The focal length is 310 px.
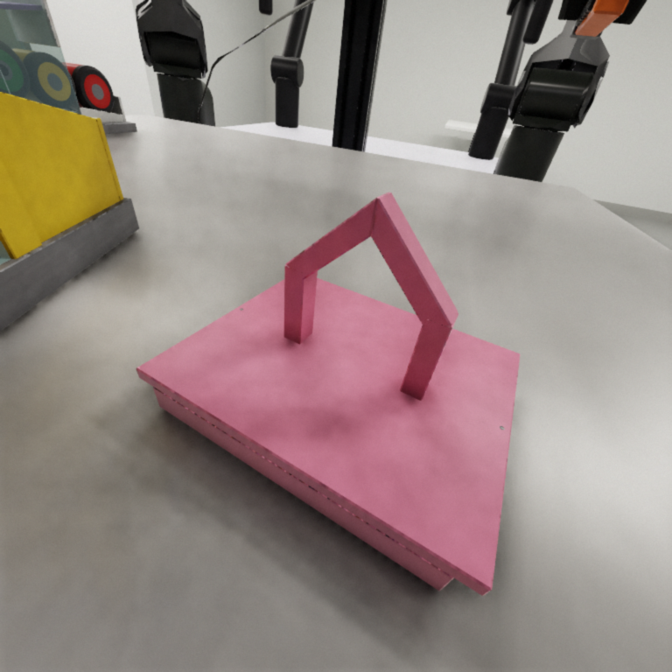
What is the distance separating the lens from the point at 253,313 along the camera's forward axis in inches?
3.34

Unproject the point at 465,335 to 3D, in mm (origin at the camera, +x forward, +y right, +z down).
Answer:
(88, 36, 0)

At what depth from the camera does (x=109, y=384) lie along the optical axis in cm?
7.4

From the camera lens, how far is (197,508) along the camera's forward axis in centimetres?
5.5

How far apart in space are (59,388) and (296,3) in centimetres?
125.3

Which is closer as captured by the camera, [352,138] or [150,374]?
[150,374]

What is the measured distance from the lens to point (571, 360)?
0.334ft

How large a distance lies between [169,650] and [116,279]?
106mm

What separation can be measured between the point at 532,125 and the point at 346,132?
30.6 centimetres

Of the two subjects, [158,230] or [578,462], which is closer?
[578,462]

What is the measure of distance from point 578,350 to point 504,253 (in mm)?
84

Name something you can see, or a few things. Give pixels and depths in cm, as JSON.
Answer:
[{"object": "pink plate", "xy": [406, 452], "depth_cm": 5.7}]

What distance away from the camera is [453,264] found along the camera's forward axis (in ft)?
0.500

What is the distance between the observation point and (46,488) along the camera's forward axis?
55 mm

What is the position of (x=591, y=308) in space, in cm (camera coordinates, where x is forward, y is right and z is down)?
(13.2, 10.8, -1.2)

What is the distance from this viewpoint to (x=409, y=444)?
0.190 ft

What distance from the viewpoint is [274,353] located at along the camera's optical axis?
0.073m

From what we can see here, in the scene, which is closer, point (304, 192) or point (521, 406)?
point (521, 406)
